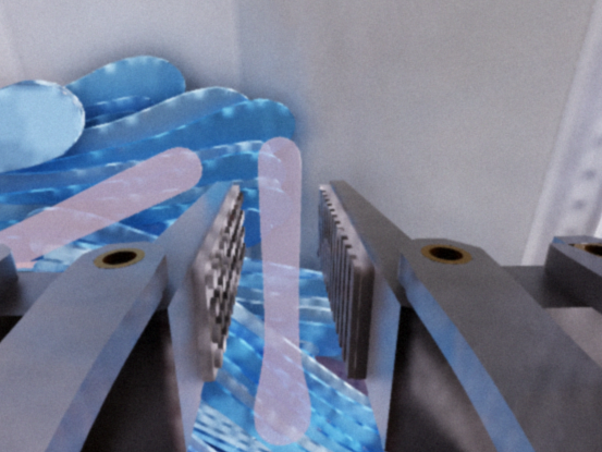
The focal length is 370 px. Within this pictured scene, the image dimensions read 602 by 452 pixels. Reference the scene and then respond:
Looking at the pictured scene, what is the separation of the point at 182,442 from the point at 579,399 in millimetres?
46

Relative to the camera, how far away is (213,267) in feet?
0.199

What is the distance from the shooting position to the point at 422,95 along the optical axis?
4.67 inches

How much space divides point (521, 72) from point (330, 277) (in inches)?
3.22

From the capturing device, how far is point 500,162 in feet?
0.390

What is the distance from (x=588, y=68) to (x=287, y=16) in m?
0.089

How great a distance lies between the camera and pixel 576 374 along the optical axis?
28 millimetres

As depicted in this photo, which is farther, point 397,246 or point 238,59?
point 238,59

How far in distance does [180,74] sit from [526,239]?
0.426ft

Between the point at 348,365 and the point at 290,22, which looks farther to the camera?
the point at 290,22

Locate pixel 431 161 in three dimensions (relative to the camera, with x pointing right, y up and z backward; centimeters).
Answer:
(4.3, 2.2, -12.6)

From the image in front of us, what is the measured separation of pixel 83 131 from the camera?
11.4 cm

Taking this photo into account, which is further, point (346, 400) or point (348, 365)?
point (346, 400)

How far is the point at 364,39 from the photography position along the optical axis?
118 mm

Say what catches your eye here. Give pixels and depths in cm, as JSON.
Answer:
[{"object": "pink spatula", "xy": [289, 394], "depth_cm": 14.0}]

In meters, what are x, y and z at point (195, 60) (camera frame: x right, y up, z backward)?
(-0.039, 0.061, -0.134)

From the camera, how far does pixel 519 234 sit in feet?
0.412

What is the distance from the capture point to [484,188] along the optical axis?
123 millimetres
